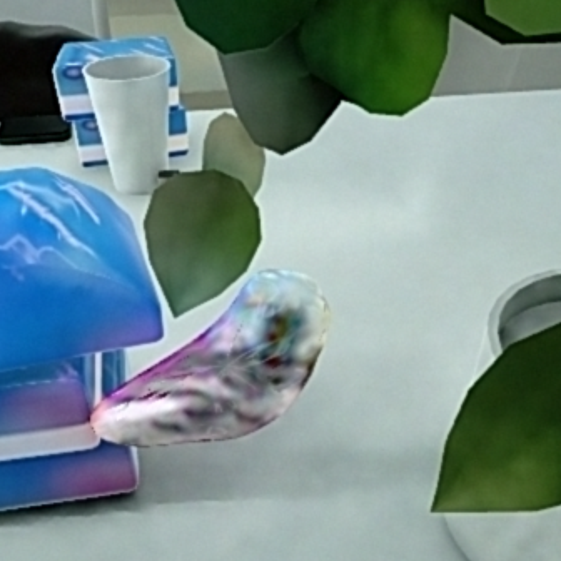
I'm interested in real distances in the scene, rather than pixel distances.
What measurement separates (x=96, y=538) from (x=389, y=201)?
1.537ft

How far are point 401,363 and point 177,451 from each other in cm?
18.2

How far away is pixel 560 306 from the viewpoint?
0.278 m

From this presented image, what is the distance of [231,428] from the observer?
0.258m

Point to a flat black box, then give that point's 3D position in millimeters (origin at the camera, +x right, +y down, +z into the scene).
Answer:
(60, 131), at (-303, -188, 708)

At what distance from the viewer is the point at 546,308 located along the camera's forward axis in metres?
0.276

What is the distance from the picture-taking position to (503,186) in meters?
0.649

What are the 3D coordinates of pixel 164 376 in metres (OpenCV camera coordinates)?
(-0.060, 0.051, 0.248)

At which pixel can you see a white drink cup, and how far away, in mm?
(124,99), 529 mm

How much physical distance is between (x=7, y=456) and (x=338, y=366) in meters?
0.240

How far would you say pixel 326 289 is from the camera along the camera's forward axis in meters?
0.469

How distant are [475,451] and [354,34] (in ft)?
0.444

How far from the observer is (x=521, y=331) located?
0.853 feet

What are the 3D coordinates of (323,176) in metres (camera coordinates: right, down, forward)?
(0.041, -0.109, 0.655)

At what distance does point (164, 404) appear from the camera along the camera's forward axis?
0.253 meters

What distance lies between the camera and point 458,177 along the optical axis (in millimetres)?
663
